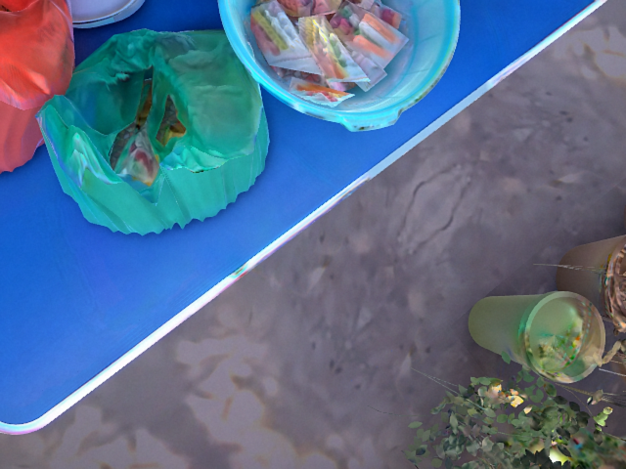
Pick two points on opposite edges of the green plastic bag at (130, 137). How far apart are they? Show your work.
True size ~ 26.3 cm
Edge pixels: (52, 165), (260, 92)
Size in pixels = sqrt((260 - 52)**2 + (165 - 92)**2) = 220 px
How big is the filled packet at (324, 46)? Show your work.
True size ~ 10.1 cm
Edge pixels: (304, 17), (349, 82)
Size in pixels = sqrt((349 - 304)**2 + (82 - 17)**2) = 79 px
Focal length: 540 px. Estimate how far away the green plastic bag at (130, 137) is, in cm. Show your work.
Depth = focal length * true size / size in pixels = 540 * 26.3 / 220 = 64.6 cm
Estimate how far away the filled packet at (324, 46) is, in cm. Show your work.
Depth = focal length * true size / size in pixels = 540 * 10.1 / 79 = 69.0 cm
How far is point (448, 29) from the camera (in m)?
0.711
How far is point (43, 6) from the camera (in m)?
0.600
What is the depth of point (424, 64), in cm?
72.9
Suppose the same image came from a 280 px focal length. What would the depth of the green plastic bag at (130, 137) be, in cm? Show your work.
Depth = focal length * true size / size in pixels = 280 * 26.3 / 220 = 33.5 cm
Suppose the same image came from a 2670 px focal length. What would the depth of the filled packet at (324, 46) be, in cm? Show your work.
Depth = focal length * true size / size in pixels = 2670 * 10.1 / 79 = 341.4 cm
